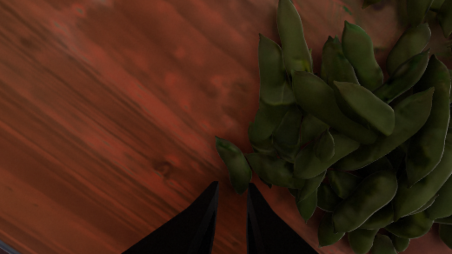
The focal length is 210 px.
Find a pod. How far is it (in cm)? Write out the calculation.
Location: (244, 172)
Edges: (225, 139), (246, 189)
Span in the image = √((246 − 225)² + (189 − 139)²) = 54 px
True span ≈ 3.0 cm
Depth = focal length × true span ÷ span in the image = 210 × 3.0 ÷ 54 = 11.7 cm
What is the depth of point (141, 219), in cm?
12.9
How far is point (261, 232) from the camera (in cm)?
6.4
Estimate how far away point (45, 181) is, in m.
0.124
